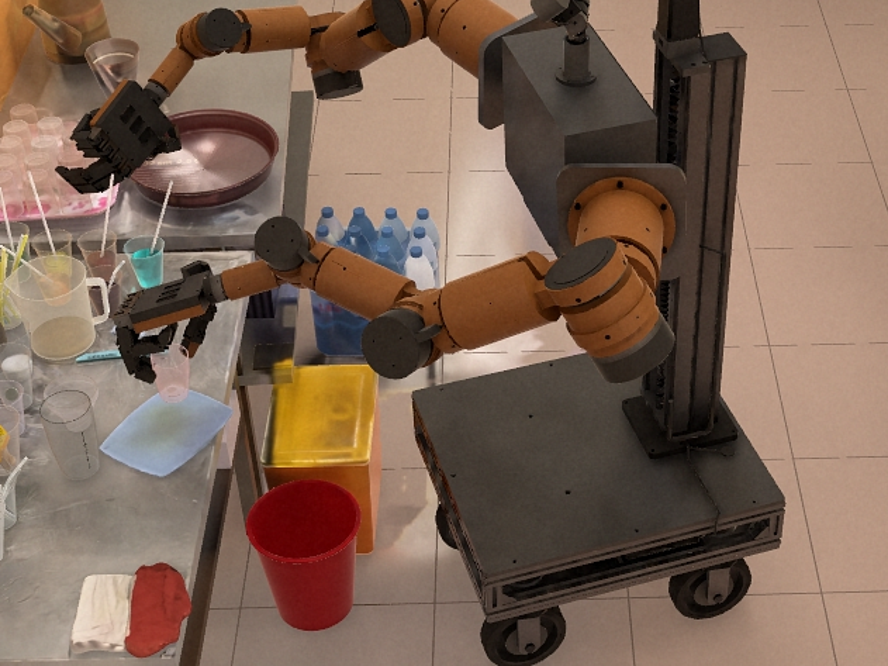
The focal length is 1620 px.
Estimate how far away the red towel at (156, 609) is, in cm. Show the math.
Physical size ~ 9.1 cm
Opposite edges: (128, 607), (189, 613)
Apparent size = sqrt((189 - 128)**2 + (613 - 607)**2) = 61 px
Depth = focal length * physical size / apparent size = 1620 * 9.1 / 61 = 241.7 cm
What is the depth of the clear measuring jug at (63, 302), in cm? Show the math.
Physical size ~ 18.5 cm
Opposite edges: (43, 256), (84, 351)
Apparent size = sqrt((84 - 43)**2 + (351 - 256)**2) = 103 px
Depth = focal length * physical size / apparent size = 1620 * 18.5 / 103 = 291.0 cm
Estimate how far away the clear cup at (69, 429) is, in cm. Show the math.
Physical size ~ 14.9 cm
Opposite edges: (62, 391), (80, 480)
Apparent size = sqrt((80 - 62)**2 + (480 - 391)**2) = 91 px
Depth = focal length * physical size / apparent size = 1620 * 14.9 / 91 = 265.3 cm
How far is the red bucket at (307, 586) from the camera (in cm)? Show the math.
Physical size ~ 30.7 cm
Opposite edges: (293, 627), (307, 480)
Apparent size = sqrt((307 - 293)**2 + (627 - 480)**2) = 148 px
Depth = focal length * physical size / apparent size = 1620 * 30.7 / 148 = 336.0 cm
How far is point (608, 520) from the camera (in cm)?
304.9
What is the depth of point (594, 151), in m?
2.572
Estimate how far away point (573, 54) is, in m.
2.628
